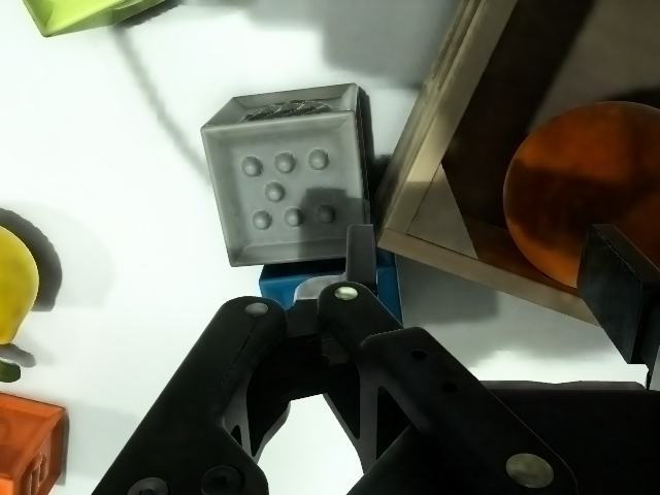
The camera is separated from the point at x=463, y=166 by 9.9 in.
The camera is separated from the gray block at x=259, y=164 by 8.2 in.
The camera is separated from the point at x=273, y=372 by 4.7 in.
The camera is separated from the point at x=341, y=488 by 13.6 in.
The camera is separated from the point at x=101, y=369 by 12.5 in.
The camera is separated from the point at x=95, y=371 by 12.5 in.
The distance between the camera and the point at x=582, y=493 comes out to 3.1 in.
